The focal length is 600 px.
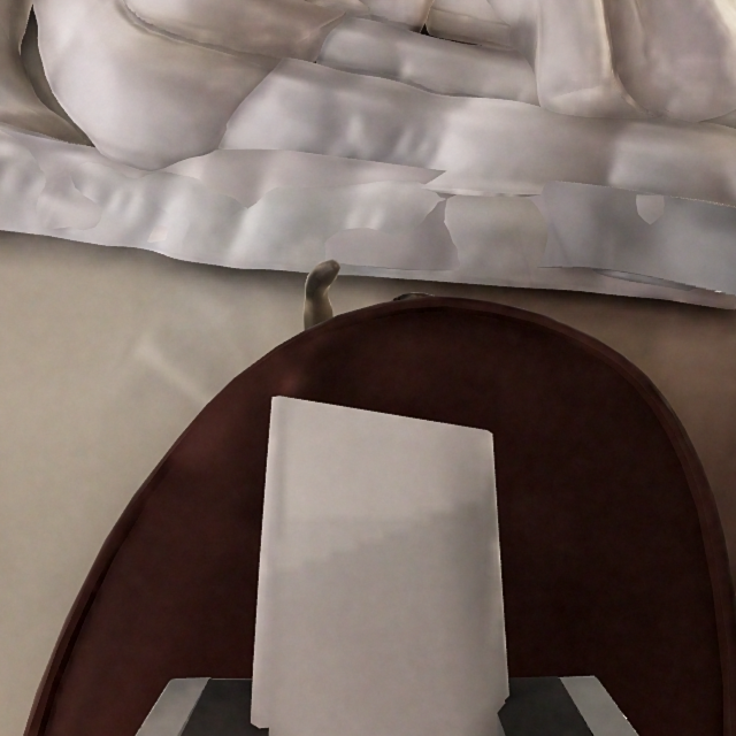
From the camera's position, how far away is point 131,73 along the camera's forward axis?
249 millimetres

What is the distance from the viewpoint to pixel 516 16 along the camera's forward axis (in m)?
0.273

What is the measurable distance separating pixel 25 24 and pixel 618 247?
1.000ft

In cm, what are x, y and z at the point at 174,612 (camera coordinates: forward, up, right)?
(14.8, -6.0, -4.7)

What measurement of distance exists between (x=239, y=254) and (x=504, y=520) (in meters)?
0.157

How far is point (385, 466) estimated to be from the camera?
0.263 ft

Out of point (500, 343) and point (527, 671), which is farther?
point (500, 343)

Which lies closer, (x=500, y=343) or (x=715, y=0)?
(x=500, y=343)

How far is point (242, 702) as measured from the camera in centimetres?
7.2

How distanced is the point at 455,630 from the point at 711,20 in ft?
0.901

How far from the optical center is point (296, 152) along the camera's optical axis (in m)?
0.268

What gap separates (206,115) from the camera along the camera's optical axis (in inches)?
10.34

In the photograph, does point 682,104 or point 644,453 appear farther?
point 682,104

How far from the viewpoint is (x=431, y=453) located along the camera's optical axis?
0.082 metres

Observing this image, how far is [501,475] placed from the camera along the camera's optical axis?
15.5 cm

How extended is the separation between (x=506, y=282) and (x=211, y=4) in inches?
6.70

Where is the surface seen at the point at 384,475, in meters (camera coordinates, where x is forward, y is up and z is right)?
(0.080, -0.014, 0.002)
